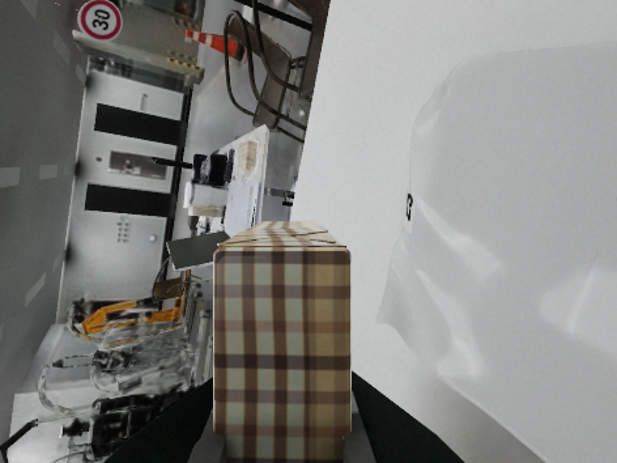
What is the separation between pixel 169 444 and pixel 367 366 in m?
0.369

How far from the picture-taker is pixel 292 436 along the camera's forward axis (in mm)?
72

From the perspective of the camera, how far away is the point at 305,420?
7.2cm

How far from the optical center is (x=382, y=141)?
0.407m

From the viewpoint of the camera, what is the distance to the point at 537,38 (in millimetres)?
254

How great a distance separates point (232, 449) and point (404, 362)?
0.319m

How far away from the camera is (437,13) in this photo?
341 millimetres

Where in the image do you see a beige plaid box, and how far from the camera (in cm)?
(296, 408), 7.1 cm

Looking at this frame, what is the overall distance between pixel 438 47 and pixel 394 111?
8.1 centimetres

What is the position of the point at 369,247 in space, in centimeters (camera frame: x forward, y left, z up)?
(41.6, -7.6, -1.7)

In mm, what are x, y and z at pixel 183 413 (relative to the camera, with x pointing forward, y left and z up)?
(77, 29, -42)

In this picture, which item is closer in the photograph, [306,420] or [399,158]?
[306,420]

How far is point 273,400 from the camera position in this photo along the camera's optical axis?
0.071 meters

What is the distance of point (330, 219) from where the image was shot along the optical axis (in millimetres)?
501

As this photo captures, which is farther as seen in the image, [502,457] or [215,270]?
[502,457]

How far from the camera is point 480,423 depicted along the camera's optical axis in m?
0.284

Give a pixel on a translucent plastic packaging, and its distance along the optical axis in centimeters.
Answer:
[514,208], 26.1 centimeters

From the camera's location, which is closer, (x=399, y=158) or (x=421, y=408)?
(x=421, y=408)

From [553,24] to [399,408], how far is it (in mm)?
309
